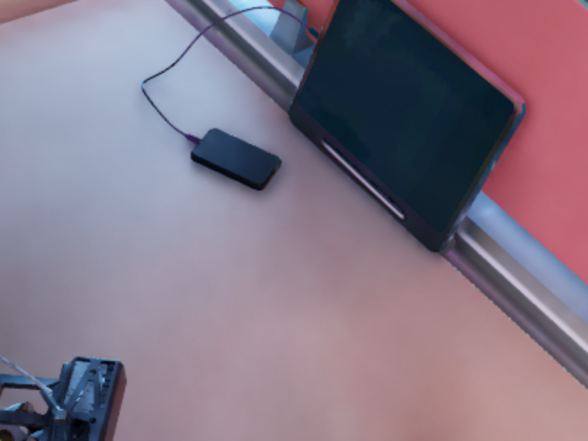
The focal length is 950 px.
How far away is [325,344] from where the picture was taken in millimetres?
1142

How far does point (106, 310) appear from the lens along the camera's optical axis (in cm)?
113.0

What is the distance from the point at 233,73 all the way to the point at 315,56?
165 millimetres

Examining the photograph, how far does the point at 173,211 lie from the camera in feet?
4.081

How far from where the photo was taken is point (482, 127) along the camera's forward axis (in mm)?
1158

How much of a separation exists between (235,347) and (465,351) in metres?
0.283

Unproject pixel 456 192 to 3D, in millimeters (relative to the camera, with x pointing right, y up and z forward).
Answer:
(207, 36, 1207)

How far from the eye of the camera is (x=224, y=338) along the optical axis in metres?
1.127

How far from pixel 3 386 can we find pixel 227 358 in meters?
0.504

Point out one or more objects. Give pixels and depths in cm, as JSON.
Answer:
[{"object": "black tablet", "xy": [419, 101], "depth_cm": 121.4}, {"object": "black rectangular slab", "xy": [233, 163], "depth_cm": 129.9}]

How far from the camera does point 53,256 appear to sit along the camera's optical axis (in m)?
1.169

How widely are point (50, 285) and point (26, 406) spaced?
1.509ft

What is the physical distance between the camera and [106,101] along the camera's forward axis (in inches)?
53.37

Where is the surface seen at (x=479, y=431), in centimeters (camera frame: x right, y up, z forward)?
(21.7, -24.8, 109.0)

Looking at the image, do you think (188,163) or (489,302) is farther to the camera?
(188,163)

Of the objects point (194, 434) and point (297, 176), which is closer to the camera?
point (194, 434)

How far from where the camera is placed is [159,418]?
1047 millimetres

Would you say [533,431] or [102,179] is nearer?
[533,431]
